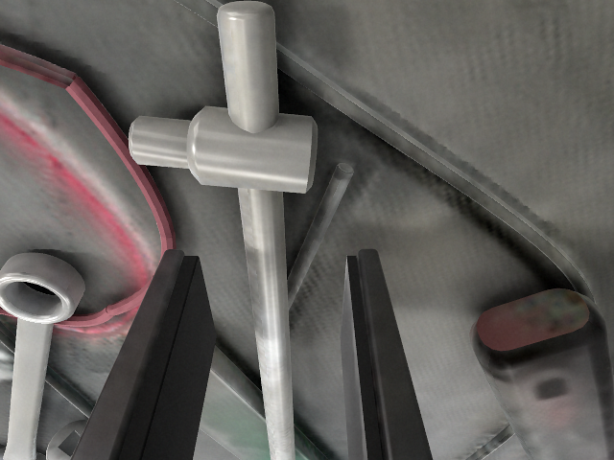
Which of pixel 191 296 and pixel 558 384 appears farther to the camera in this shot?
pixel 558 384

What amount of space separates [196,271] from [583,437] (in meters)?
0.139

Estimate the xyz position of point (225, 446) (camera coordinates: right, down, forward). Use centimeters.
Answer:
(-3.1, 8.3, 16.5)

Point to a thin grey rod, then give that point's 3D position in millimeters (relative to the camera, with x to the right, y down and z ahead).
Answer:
(294,287), at (-3, 15, 114)

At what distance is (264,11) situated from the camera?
0.066 meters

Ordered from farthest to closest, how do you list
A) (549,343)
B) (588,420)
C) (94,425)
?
(588,420) → (549,343) → (94,425)

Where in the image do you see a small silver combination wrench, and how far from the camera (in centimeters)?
[46, 270], 10.6 centimeters

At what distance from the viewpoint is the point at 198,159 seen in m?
0.076

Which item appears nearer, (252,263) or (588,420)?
(252,263)

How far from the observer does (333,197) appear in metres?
0.095

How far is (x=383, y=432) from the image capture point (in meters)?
0.061

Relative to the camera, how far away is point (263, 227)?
0.089 meters

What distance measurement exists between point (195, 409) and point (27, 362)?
3.05 inches

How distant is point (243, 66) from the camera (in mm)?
69

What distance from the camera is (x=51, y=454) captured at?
15.9 cm

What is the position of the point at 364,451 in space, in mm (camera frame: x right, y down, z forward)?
(8, 32, 62)

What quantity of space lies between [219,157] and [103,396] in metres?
0.042

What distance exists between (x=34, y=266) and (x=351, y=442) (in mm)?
85

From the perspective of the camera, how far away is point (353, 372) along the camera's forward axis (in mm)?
76
